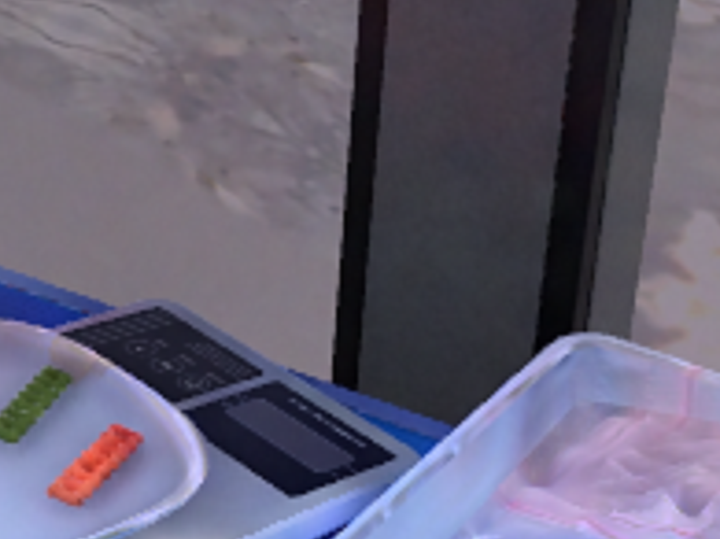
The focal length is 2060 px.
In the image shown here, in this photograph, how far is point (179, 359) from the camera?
0.826 m

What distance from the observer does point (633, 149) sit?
1.072 m

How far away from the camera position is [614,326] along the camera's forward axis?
3.719 ft

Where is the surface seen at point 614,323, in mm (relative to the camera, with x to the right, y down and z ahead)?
(140, 29, 1132)

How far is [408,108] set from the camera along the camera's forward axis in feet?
3.534

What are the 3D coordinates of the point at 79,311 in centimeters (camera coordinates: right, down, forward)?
(-11.9, 1.8, 88.4)

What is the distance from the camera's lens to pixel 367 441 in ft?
2.585

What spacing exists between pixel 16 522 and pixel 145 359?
0.452 feet

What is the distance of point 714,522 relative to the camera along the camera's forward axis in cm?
69.3

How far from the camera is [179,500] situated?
70.7 centimetres

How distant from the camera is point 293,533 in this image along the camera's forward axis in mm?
737

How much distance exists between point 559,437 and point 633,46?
34.0 centimetres

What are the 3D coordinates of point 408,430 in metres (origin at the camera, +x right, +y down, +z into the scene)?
(0.019, 0.063, 0.821)

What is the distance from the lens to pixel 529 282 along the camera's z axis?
1081 millimetres
